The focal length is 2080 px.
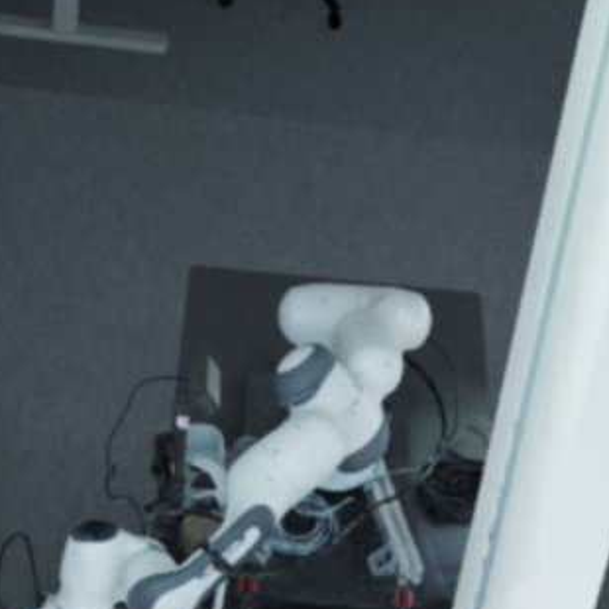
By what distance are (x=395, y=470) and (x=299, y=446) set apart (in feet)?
2.248

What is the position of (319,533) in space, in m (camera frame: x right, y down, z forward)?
(0.026, 0.401, 3.645)

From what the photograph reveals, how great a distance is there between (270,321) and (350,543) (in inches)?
26.18

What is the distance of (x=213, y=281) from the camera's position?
4.265 meters

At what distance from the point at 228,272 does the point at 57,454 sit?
877 millimetres

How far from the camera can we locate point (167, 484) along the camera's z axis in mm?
3352

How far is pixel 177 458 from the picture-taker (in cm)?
321.6

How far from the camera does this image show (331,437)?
3.135 metres

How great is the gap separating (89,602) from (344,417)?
48.4 centimetres

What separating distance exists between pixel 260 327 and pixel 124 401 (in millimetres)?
1054

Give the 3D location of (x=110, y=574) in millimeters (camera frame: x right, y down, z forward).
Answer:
(-287, 402, 3080)

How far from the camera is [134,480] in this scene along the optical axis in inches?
192.52

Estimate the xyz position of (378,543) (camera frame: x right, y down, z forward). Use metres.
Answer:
(0.130, 0.419, 3.663)

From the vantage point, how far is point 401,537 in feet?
11.941

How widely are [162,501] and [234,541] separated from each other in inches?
10.14

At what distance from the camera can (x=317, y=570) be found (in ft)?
11.778

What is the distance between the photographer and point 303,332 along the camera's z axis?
3503mm

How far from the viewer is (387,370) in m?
3.265
